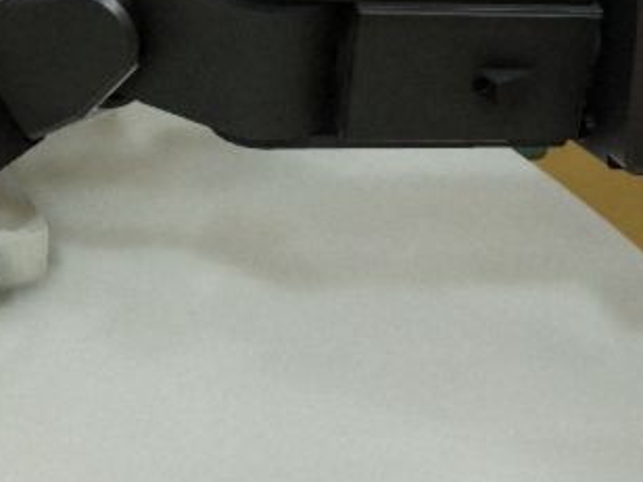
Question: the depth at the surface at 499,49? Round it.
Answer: 0.60 meters

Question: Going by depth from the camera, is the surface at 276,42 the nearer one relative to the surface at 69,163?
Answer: yes

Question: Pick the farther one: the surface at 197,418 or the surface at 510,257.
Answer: the surface at 510,257

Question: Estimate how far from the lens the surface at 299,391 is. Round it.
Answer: 0.69 meters

